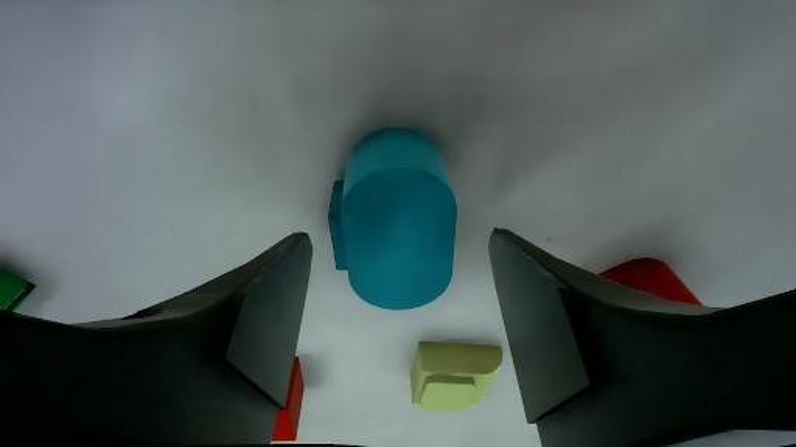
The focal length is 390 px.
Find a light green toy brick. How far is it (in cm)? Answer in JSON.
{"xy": [465, 376], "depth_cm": 20.6}
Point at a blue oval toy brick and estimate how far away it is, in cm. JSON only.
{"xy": [395, 171], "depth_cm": 11.9}
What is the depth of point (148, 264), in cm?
17.7
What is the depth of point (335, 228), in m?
0.134
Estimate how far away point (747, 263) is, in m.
0.193
